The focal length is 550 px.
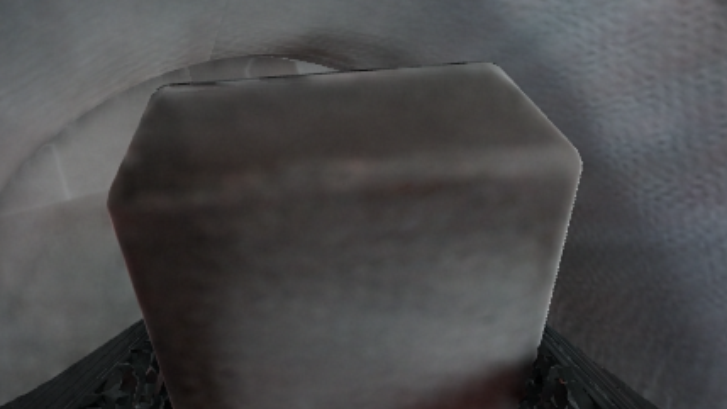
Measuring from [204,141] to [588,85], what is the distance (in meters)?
0.18

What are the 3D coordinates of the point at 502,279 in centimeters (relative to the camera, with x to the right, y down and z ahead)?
(1.8, 0.9, 7.2)

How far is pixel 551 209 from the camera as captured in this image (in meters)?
0.07

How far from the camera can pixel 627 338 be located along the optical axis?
9.65 inches

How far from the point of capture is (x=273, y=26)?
0.21 m

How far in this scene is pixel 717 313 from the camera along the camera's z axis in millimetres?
210

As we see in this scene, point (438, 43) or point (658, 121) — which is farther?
point (438, 43)

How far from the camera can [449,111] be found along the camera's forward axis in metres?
0.07

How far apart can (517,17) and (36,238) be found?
0.653 feet

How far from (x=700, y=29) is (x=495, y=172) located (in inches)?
5.49

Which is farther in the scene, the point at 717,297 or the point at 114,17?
the point at 717,297

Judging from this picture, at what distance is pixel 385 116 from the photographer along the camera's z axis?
0.07 metres

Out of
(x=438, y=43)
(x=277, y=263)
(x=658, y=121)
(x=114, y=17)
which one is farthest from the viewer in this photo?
(x=438, y=43)

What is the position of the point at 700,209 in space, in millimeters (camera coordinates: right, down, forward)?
(122, 1, 205)

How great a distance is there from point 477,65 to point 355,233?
0.116 ft

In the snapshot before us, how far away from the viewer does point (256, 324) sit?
0.07 metres

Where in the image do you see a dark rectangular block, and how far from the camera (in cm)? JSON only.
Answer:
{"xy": [392, 345], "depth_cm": 7.7}

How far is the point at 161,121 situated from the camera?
0.07m
